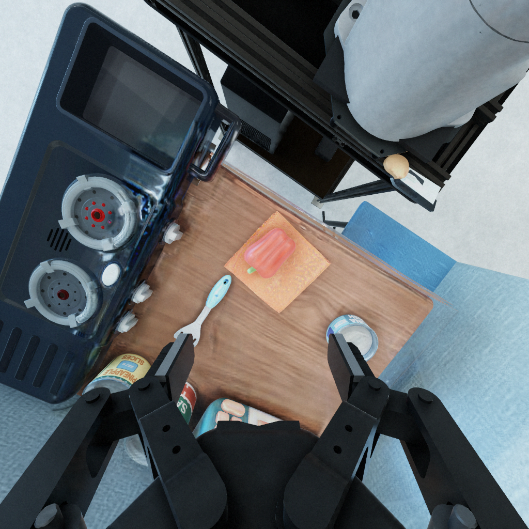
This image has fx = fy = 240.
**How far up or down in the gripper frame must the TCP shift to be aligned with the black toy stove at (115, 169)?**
up 116 mm

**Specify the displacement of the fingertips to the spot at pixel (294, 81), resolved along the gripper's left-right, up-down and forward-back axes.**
right 39 mm, up 222 mm, forward 210 mm

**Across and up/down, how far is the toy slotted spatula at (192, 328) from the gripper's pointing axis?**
left 102 mm, down 96 mm

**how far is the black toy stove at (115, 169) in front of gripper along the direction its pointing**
about 151 mm

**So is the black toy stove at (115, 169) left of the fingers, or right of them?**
left

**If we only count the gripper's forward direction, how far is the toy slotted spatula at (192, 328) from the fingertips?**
about 164 mm

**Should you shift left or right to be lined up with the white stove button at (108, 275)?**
left

